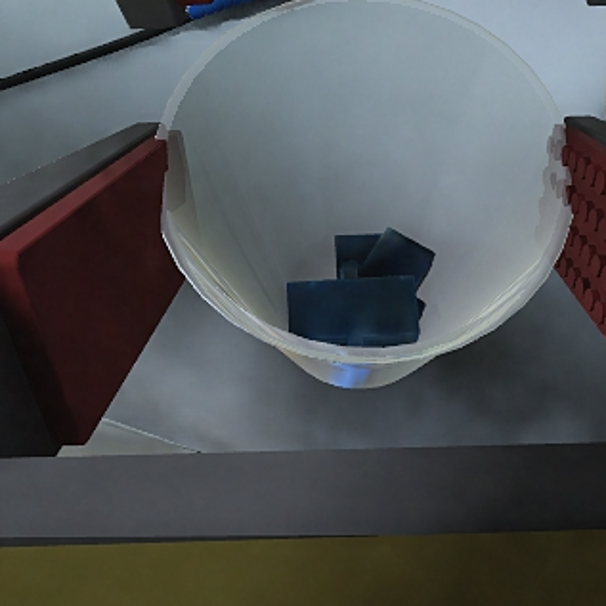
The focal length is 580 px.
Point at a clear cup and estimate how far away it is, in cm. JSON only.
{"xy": [406, 100], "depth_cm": 11.5}
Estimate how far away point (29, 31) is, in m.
0.179
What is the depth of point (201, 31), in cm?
18.0
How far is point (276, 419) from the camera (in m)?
0.145
